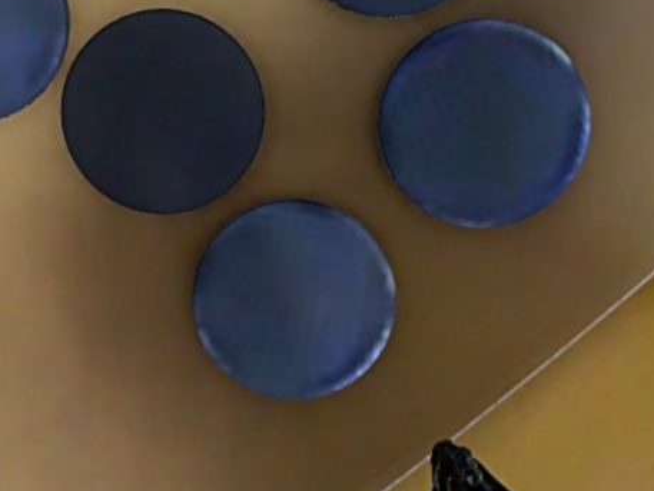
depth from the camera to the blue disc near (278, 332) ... 0.16m
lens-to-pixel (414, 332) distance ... 0.17m
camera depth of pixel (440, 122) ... 0.16m
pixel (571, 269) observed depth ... 0.17m
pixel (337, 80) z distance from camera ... 0.16m
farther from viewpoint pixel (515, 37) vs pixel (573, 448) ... Pixel (573, 448)
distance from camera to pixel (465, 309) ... 0.17m
